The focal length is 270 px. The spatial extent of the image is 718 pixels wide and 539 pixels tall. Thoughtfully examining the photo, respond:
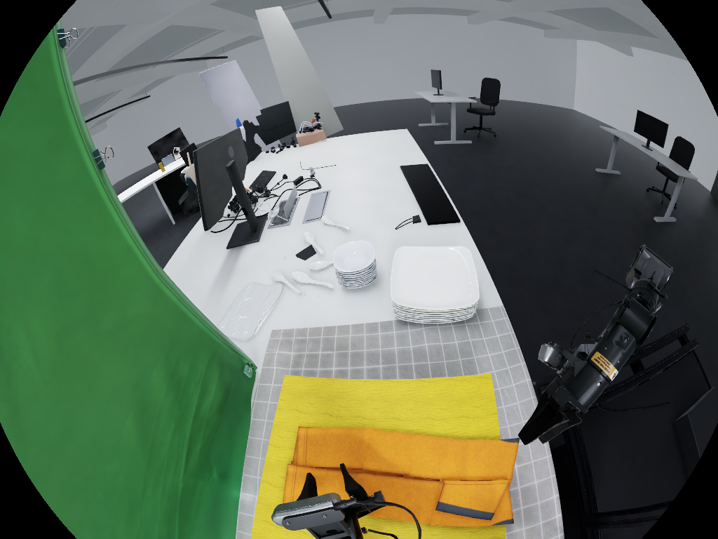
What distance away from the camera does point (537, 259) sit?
5.873 feet

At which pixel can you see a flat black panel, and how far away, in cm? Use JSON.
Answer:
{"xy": [428, 205], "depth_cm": 109.1}

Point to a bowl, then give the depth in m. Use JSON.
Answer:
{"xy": [362, 254], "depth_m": 0.818}

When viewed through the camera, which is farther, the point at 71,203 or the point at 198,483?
the point at 198,483

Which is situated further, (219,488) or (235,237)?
(235,237)

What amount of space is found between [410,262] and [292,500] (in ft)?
2.17

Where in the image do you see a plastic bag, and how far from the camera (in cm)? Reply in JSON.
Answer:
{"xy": [253, 295], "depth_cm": 83.5}

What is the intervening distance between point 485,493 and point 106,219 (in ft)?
2.29

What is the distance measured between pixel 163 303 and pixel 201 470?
32.6 centimetres

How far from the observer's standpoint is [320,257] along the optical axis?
0.95 metres

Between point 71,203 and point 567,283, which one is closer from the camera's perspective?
point 71,203

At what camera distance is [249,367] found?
612 mm

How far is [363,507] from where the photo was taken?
0.26 m

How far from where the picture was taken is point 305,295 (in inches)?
32.47

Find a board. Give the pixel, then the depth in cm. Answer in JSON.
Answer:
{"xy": [450, 408], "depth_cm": 43.6}

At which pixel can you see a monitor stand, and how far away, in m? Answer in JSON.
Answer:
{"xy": [245, 228], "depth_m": 1.182}

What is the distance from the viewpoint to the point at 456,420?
41.6cm

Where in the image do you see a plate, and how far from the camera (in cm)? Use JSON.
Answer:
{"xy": [451, 267], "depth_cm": 73.2}

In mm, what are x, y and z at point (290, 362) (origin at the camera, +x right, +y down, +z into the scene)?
(-177, 241, 653)

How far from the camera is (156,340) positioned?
1.084 ft

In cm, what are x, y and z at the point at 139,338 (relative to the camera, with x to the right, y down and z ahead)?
(-32.4, 10.2, 29.4)

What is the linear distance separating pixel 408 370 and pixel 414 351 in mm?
56

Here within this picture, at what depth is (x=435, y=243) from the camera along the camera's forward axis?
3.029 ft
